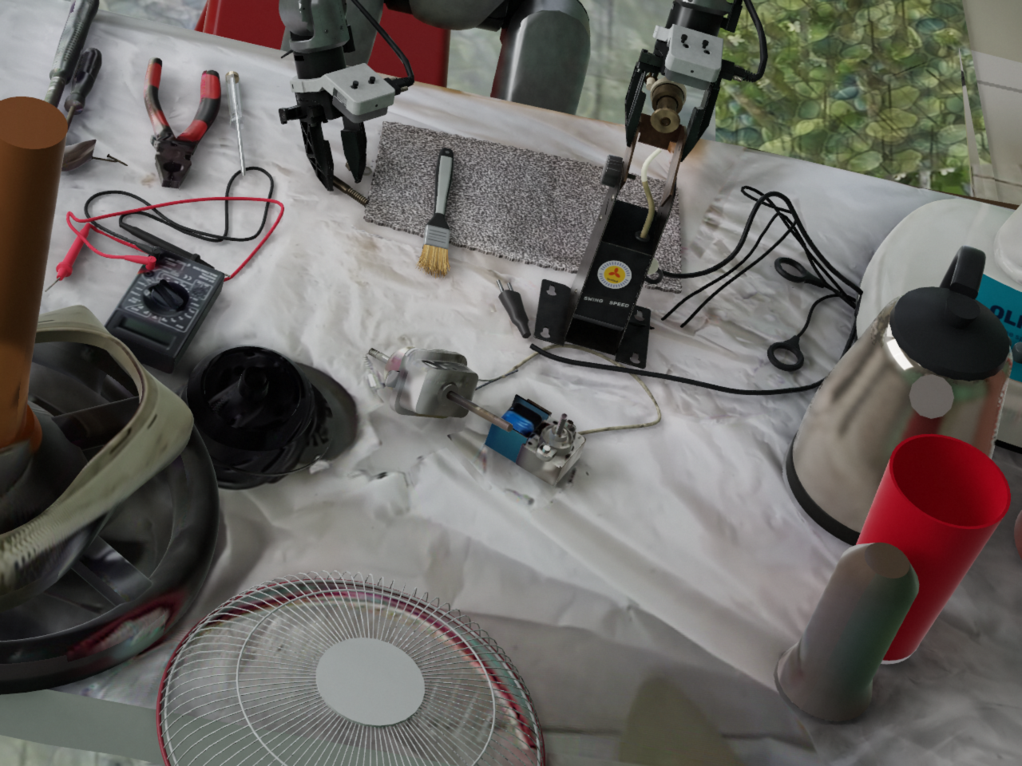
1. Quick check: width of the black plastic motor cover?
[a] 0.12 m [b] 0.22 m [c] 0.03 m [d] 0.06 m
[a] 0.12 m
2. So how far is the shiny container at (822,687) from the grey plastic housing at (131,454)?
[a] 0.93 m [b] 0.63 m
[b] 0.63 m
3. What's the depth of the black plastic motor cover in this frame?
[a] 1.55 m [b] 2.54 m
[b] 2.54 m
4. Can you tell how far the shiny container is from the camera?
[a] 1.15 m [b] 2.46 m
[b] 2.46 m
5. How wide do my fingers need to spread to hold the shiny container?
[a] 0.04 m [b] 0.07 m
[b] 0.07 m
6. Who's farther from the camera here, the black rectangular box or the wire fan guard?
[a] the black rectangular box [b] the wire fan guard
[a] the black rectangular box
